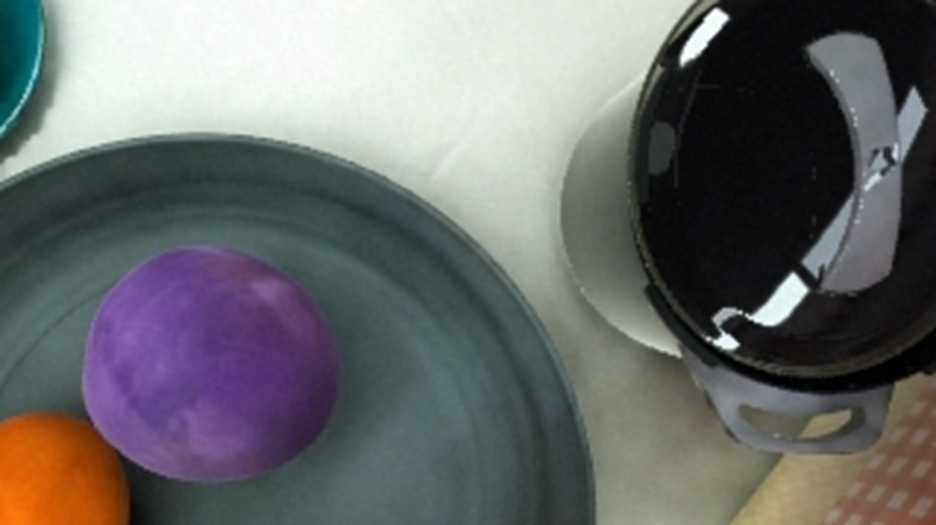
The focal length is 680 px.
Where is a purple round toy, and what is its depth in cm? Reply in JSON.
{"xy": [171, 376], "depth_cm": 16.1}
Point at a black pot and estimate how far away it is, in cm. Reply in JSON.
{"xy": [588, 224], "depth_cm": 21.5}
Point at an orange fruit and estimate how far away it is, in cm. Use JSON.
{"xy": [24, 476], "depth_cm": 19.2}
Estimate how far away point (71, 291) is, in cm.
23.6
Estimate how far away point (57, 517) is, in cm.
19.4
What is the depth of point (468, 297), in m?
0.243
